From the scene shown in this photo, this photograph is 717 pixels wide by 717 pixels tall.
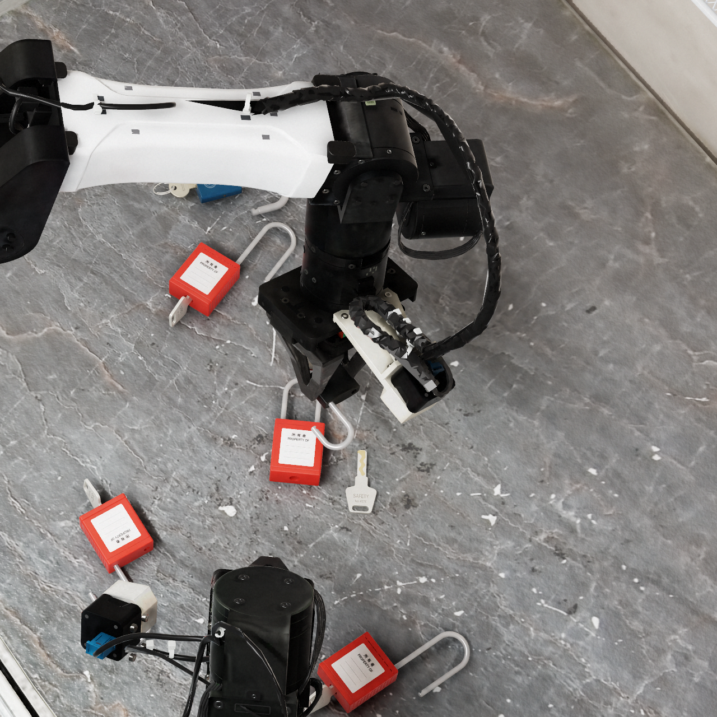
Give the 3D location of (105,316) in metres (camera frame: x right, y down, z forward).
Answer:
(-0.200, -0.033, 1.706)

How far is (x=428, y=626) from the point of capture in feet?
5.26

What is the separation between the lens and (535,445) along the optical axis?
1678 millimetres

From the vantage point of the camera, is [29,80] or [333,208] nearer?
[29,80]

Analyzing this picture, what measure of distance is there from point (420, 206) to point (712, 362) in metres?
0.36

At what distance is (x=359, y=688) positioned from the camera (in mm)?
1557

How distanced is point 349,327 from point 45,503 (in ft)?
0.94

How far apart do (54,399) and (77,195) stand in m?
0.18

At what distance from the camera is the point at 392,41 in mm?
1844

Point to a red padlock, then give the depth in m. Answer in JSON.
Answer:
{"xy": [208, 274], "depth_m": 1.705}

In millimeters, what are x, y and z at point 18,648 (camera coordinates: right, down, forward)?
(-248, 212, 1577)

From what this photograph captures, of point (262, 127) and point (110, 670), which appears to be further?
point (110, 670)

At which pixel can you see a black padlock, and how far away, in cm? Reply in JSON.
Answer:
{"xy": [341, 388], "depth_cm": 160.8}

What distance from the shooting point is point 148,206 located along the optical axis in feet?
5.76

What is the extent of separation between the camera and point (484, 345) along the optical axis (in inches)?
67.52

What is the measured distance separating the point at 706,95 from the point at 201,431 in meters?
0.51

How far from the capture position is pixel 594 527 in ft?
5.41

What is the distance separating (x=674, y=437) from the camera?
1.69 metres

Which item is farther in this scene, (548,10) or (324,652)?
(548,10)
